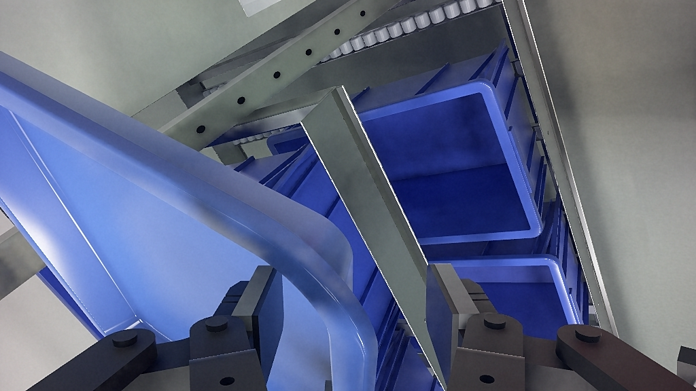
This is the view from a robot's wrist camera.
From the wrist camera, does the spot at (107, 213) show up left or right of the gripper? Left
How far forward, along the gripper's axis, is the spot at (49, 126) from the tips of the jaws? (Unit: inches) Roughly 0.4 inches
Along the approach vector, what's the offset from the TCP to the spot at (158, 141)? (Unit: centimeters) Roughly 2.4 centimeters
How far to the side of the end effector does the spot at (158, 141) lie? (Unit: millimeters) Left: 65 millimeters
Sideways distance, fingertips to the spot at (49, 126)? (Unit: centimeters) Left: 9.3 centimeters
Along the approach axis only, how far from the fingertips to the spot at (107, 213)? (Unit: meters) Roughly 0.126 meters
